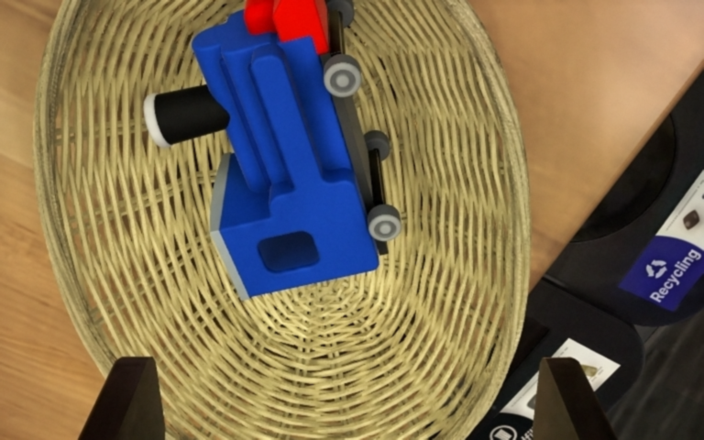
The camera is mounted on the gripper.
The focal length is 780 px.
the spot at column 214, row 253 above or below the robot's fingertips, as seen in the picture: above
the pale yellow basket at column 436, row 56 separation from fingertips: 136 millimetres
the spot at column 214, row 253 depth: 328 millimetres
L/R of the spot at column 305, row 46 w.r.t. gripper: left
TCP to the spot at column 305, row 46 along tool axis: 95 millimetres
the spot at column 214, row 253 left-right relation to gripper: left
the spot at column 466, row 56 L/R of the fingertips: right
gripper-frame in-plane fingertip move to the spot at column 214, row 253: left: 57 millimetres and down: 55 millimetres
